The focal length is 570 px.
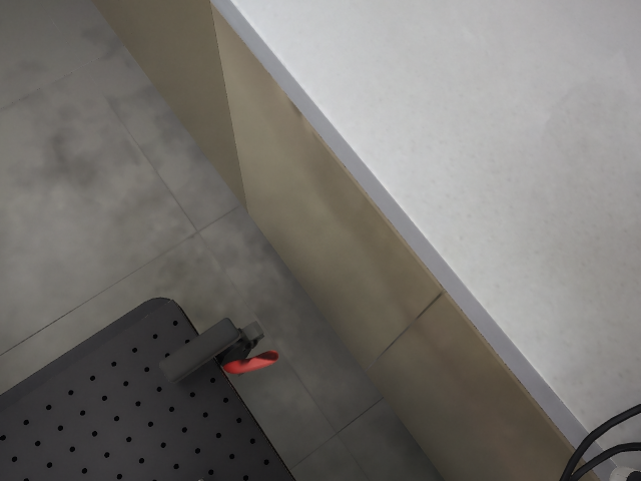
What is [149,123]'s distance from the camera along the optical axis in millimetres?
1535

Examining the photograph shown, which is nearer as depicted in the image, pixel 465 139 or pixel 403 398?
pixel 465 139

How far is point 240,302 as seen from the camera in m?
1.38

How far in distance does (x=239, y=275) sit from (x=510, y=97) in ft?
3.04

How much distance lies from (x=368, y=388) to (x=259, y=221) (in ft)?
1.50

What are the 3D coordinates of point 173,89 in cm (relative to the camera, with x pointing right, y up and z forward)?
(-33.0, 33.9, 128.8)

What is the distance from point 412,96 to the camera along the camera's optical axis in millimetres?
595

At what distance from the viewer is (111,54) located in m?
1.60

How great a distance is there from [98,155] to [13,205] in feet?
0.79

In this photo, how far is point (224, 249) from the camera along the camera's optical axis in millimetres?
1426

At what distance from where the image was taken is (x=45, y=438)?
1.897ft

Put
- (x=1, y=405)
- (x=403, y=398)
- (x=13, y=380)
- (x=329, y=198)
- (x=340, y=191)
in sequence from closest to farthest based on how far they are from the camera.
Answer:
(x=1, y=405), (x=340, y=191), (x=329, y=198), (x=403, y=398), (x=13, y=380)

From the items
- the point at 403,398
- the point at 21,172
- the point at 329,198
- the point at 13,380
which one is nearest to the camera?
the point at 329,198

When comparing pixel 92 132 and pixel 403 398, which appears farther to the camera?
pixel 92 132

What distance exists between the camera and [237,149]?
1081 millimetres

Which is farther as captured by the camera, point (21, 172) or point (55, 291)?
point (21, 172)

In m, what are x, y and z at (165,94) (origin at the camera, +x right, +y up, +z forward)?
(-0.383, 0.361, 1.418)

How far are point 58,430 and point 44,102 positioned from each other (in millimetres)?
1210

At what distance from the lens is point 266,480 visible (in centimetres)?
57.5

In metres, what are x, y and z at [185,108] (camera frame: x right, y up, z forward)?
(-0.305, 0.298, 1.296)

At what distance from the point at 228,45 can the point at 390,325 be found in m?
0.47

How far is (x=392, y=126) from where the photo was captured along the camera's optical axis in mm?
581

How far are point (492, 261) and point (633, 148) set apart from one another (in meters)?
0.20
